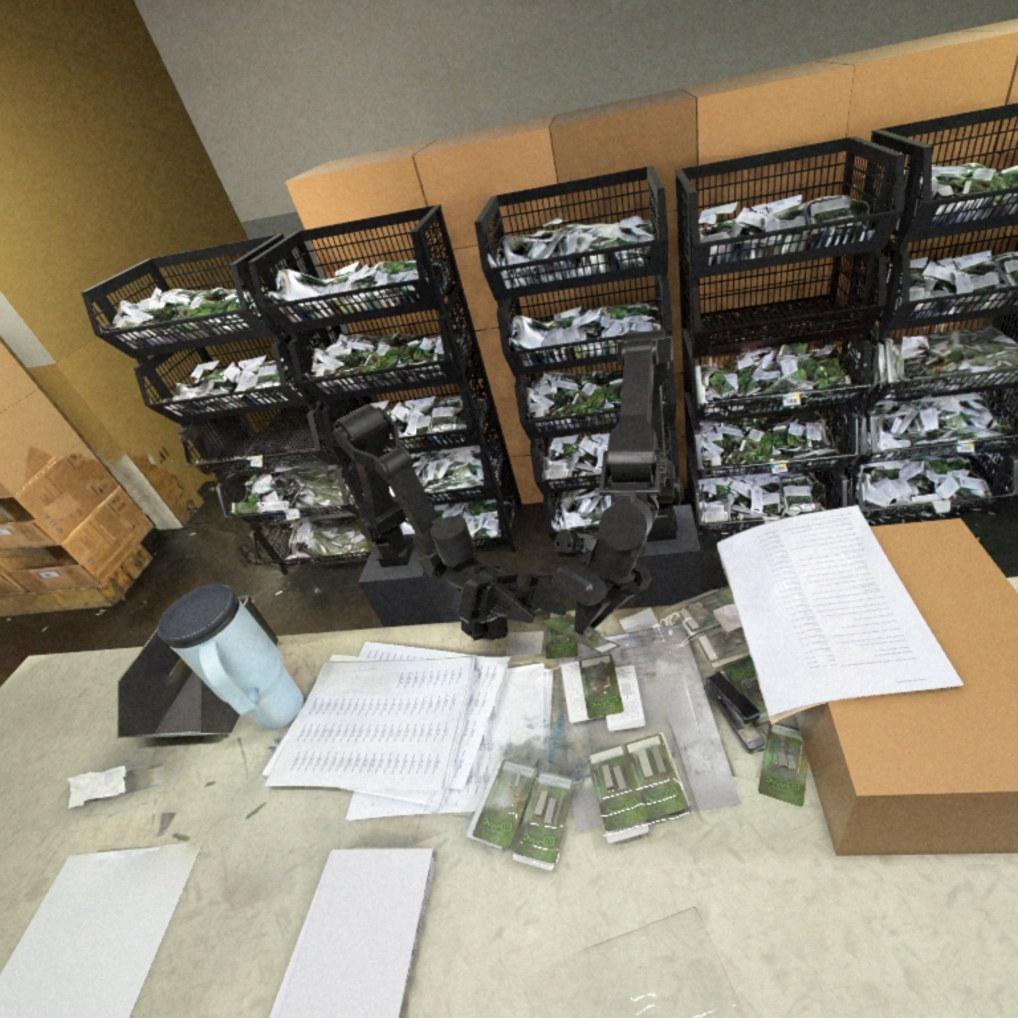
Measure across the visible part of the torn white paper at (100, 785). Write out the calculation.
Real size ≈ 8.6 cm
Edge pixels: (71, 792), (123, 780)
Size in pixels = √((123 - 71)² + (792 - 780)²) = 53 px
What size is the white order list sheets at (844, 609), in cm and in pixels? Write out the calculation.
Real size ≈ 21.2 cm
Edge pixels: (746, 640), (906, 591)
Size in pixels = √((906 - 746)² + (640 - 591)²) = 167 px
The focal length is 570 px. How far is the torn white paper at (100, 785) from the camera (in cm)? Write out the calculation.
Depth = focal length · real size / size in pixels = 570 · 8.6 / 53 = 92.5 cm
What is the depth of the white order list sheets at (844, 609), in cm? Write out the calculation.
Depth = focal length · real size / size in pixels = 570 · 21.2 / 167 = 72.4 cm
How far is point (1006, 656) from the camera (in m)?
0.654
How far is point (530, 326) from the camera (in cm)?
203.0
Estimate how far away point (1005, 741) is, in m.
0.584
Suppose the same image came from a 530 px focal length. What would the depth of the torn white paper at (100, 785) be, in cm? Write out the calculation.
Depth = focal length · real size / size in pixels = 530 · 8.6 / 53 = 86.0 cm
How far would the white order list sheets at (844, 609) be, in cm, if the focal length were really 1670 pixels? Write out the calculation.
Depth = focal length · real size / size in pixels = 1670 · 21.2 / 167 = 212.0 cm
